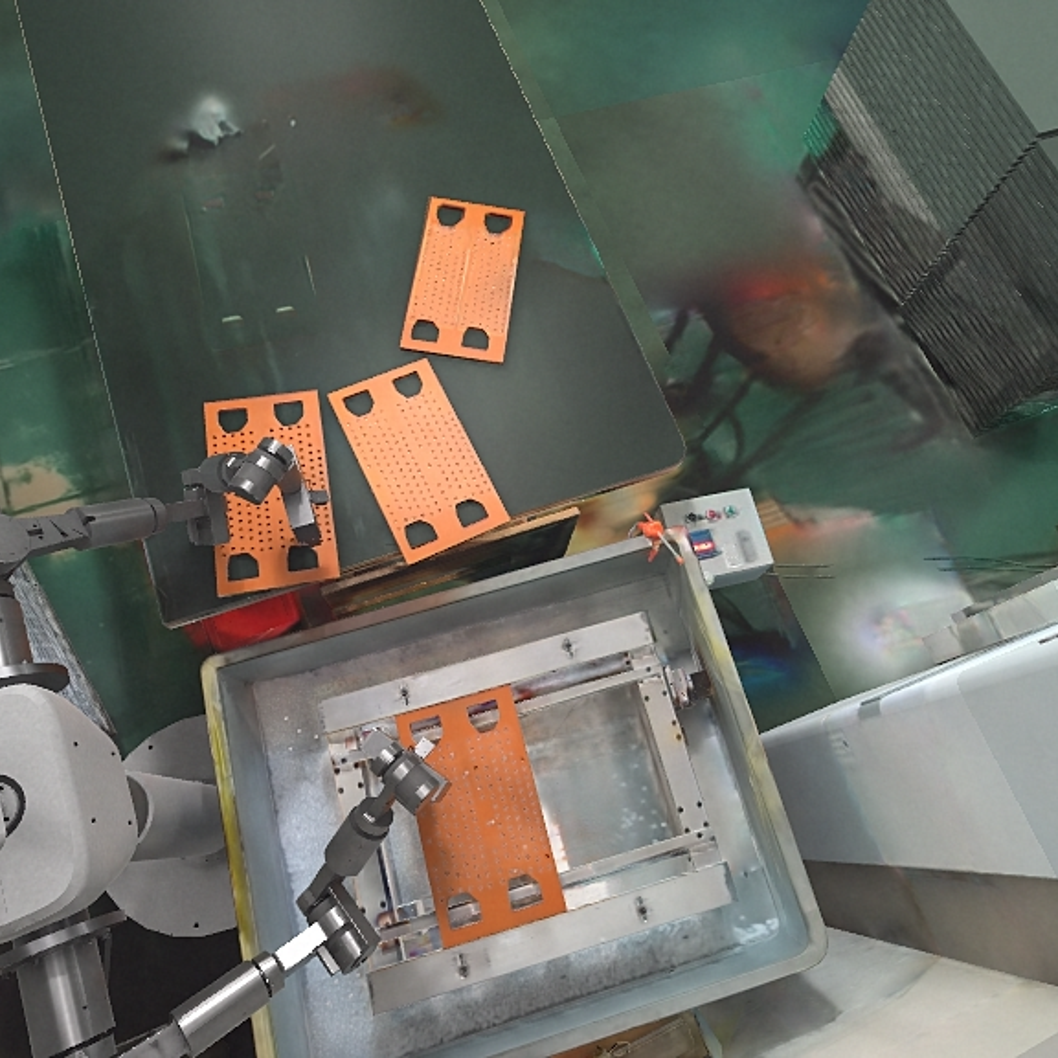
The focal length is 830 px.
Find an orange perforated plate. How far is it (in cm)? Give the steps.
Position in the image: (463, 855)
Endpoints: (447, 701), (505, 929)
Apparent size = sqrt((505 - 447)^2 + (929 - 701)^2) = 235 px
Real size: about 44.4 cm
Distance = focal length * real size / apparent size = 830 * 44.4 / 235 = 156.8 cm
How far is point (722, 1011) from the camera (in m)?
1.853
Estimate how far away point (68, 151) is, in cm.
201.2
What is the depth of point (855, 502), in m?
2.831
